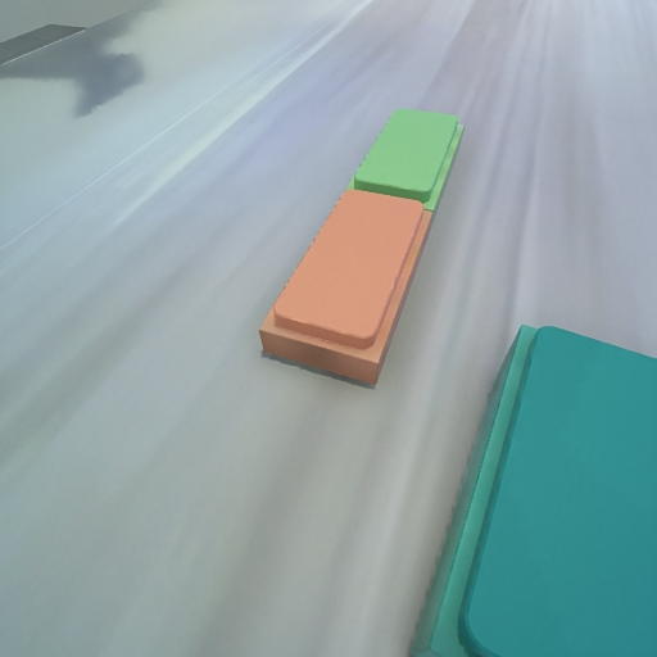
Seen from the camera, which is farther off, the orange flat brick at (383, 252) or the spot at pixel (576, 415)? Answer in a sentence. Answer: Of the orange flat brick at (383, 252) and the spot at pixel (576, 415), the camera is farther from the orange flat brick at (383, 252).
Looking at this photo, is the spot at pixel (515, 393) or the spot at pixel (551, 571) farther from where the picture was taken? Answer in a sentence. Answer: Between the spot at pixel (515, 393) and the spot at pixel (551, 571), the object deeper in the scene is the spot at pixel (515, 393).
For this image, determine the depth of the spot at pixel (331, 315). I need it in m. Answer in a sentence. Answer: In camera coordinates, the spot at pixel (331, 315) has a depth of 0.10 meters.
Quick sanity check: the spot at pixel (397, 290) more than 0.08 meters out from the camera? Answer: yes
